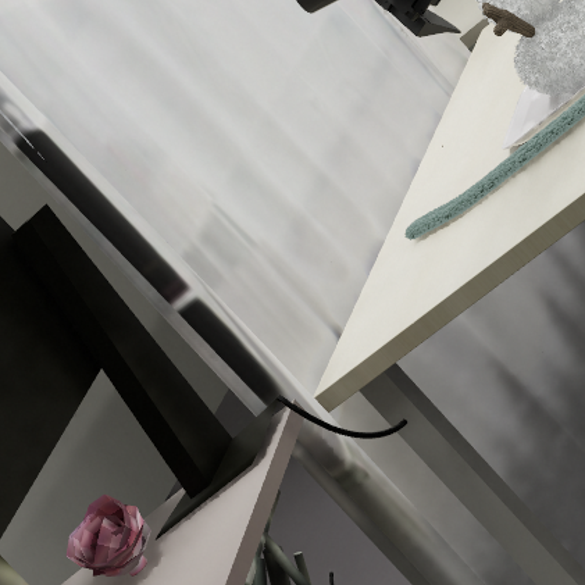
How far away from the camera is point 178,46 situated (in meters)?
3.589

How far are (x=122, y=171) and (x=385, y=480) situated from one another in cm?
47.2

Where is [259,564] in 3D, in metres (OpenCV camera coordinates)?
(-0.036, 0.292, 3.007)

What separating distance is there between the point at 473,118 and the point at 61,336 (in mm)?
967

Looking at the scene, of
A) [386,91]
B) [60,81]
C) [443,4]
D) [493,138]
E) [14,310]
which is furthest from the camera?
[443,4]

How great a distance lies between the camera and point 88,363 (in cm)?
309.1

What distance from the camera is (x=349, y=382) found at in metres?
3.165

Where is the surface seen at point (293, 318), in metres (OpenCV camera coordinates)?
(0.002, 0.032, 3.360)

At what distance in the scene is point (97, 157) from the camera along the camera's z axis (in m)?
3.230

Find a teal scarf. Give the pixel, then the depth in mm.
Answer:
[544, 135], 3328 mm

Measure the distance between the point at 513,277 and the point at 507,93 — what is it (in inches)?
12.06

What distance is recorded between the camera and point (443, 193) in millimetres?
3582

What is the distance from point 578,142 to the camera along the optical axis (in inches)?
127.49

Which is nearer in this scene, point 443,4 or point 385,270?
point 385,270

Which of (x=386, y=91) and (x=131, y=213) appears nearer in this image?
(x=131, y=213)

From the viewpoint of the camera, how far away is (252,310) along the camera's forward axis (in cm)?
329.8

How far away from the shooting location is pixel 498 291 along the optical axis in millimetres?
3943

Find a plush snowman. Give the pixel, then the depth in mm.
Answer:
(541, 15), 3485 mm

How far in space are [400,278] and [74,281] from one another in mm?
457
